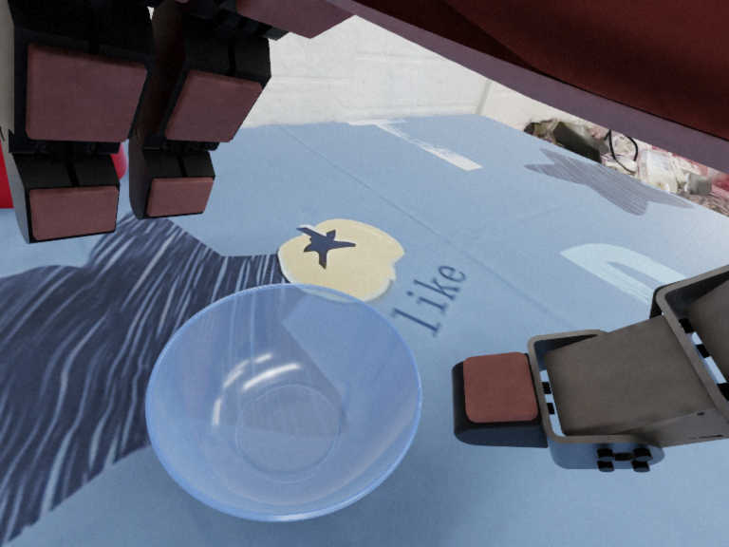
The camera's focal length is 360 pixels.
Measure how far the clear blue plastic bowl @ (324,387) and point (272,31) are from each other. Answer in millimetres.
Approximately 145 millimeters

Point (223,19) — depth? Answer in millimetres.
Approximately 99 millimeters

What's the distance from my viewpoint to the clear blue plastic bowl @ (324,387)? Answer in millimetres.
Approximately 176 millimeters

Tell me the distance from the camera to point (237,91). Answer in millimetres.
Approximately 115 millimeters

distance camera point (272,31)
Answer in millimetres.
Approximately 108 millimeters

I'd like the distance from the camera to point (87,126). Answer in millimetres.
Approximately 101 millimeters

So how far away from us is point (466,412) in this picture? Answer in millimetres.
Approximately 111 millimeters

